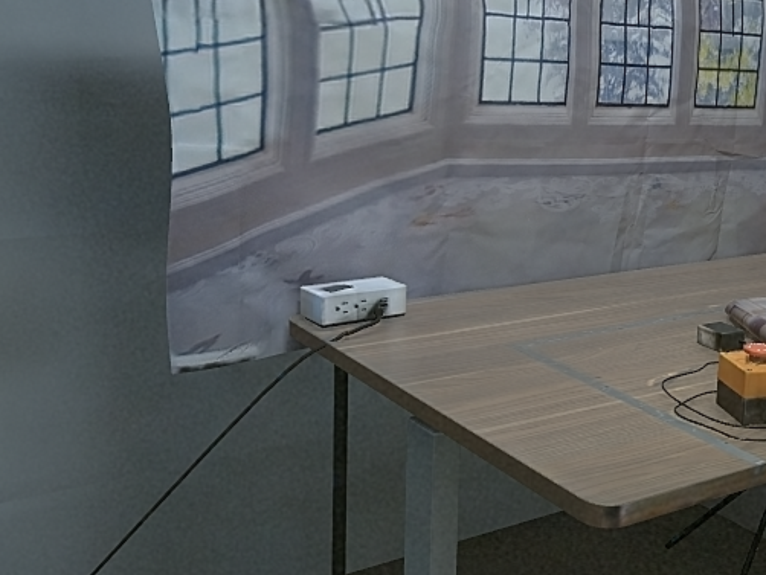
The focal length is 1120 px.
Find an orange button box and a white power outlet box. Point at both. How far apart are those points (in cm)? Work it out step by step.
Orange button box: at (754, 389), depth ≈ 127.7 cm
White power outlet box: at (359, 296), depth ≈ 161.7 cm
Offset across the image ≈ 51.2 cm
Depth offset = 161.7 - 127.7 = 34.0 cm
Distance = √(offset across the image² + depth offset²) = √(51.2² + 34.0²) = 61.5 cm
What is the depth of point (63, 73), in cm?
207.5
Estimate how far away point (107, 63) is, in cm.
211.9
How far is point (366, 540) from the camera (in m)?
2.66
